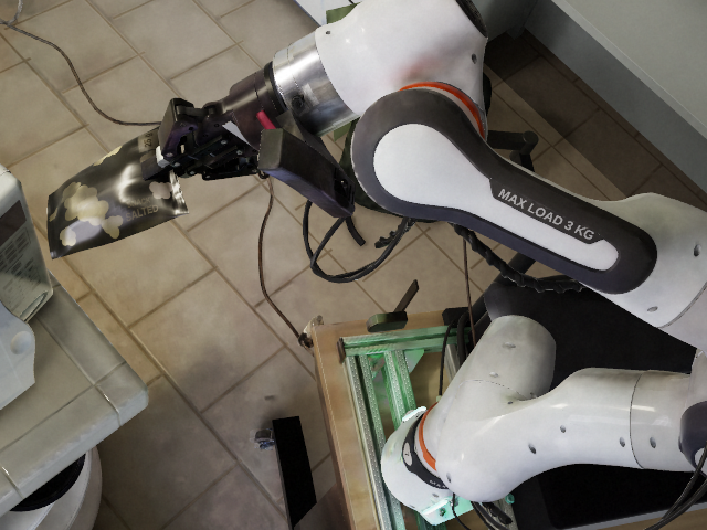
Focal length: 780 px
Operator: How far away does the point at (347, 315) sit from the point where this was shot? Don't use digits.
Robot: Two thousand two hundred fifty-five millimetres.
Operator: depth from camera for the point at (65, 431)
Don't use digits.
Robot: One thousand forty-five millimetres.
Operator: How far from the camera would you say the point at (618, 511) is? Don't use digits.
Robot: One thousand two hundred eleven millimetres.
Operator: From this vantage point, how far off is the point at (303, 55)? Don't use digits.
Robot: Six hundred seventy-eight millimetres.
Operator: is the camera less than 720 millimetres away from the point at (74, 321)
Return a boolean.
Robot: False
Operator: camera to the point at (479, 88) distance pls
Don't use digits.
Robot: Six hundred seventy-eight millimetres.
